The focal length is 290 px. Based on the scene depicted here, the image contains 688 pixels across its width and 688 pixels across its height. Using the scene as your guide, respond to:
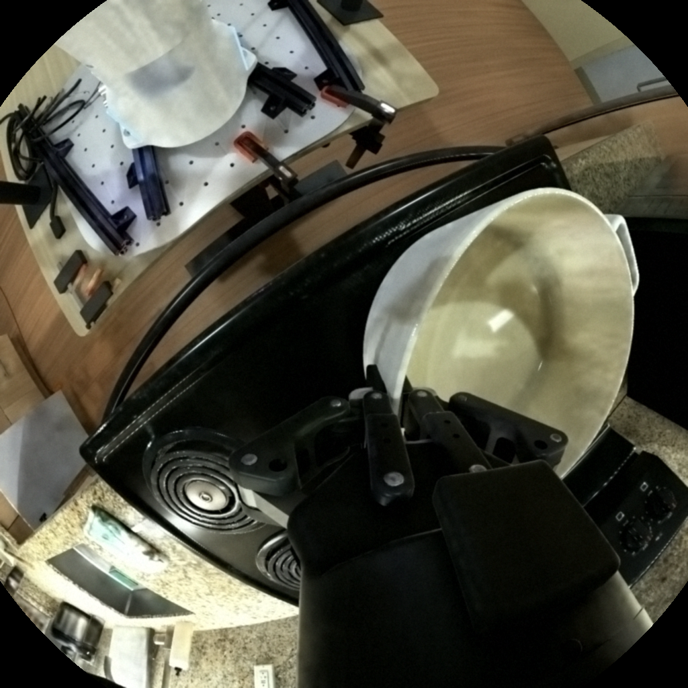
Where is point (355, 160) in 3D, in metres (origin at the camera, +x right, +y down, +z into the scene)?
(0.021, -0.346, 0.469)

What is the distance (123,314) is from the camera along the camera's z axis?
103.6 centimetres

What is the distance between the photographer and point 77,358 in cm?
103.4

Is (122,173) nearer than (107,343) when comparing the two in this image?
Yes

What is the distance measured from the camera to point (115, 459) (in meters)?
0.275

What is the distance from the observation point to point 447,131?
1030mm

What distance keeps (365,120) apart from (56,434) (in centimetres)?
165.8

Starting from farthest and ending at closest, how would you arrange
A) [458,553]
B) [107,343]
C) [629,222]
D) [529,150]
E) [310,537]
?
[107,343] > [629,222] > [529,150] > [310,537] > [458,553]

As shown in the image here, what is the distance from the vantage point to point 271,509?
0.254ft

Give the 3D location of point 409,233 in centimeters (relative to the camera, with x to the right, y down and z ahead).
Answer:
(6.3, -10.6, 25.7)

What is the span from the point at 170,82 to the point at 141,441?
0.376 m

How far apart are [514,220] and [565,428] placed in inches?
8.08

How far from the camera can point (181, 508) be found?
11.42 inches

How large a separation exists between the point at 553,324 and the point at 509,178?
172mm

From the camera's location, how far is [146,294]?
1.035m

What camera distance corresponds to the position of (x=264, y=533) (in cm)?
34.0

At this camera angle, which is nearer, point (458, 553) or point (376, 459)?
point (458, 553)
